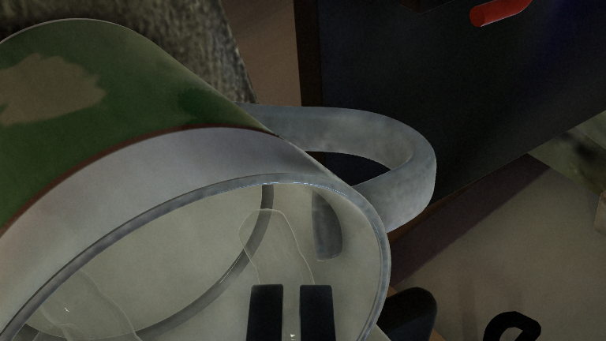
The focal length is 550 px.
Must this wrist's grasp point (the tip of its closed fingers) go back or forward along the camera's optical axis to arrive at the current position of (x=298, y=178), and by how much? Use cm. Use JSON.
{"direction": "back", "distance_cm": 3.1}

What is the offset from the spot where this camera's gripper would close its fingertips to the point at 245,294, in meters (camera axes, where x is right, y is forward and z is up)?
(-0.015, 0.038, -0.005)

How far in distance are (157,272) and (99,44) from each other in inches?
3.02

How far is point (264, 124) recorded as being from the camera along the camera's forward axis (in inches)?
6.99

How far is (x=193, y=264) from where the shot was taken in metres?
0.180

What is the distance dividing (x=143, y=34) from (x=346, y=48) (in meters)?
0.094

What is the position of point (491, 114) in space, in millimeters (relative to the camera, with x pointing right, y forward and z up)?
(114, 333, 34)

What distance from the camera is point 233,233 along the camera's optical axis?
0.176 meters

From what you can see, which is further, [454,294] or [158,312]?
[454,294]

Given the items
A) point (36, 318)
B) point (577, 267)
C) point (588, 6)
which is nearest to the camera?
point (36, 318)

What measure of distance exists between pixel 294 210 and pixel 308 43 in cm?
11.0

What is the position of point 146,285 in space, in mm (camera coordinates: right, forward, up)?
(-51, 178, -37)

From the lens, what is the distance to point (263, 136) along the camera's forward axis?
0.109 metres

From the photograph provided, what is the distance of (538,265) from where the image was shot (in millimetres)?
1905

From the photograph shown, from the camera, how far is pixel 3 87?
13.4 cm

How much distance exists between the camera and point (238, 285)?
169 mm

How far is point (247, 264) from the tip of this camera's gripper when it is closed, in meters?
0.044

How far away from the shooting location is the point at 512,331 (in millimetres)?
1768

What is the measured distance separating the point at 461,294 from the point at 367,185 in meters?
1.879

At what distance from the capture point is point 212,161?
0.092 meters

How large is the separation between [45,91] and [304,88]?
0.499ft

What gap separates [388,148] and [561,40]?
0.223m

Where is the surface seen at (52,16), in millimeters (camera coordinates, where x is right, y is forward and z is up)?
(-74, 163, 45)

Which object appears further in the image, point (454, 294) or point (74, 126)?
point (454, 294)

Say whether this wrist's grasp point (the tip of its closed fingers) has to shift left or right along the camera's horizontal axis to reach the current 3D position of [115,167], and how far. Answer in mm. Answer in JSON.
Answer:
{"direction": "left", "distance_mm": 29}

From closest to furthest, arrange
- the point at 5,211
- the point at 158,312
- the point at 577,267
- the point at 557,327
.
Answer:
the point at 5,211
the point at 158,312
the point at 557,327
the point at 577,267

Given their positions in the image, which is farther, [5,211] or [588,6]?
[588,6]
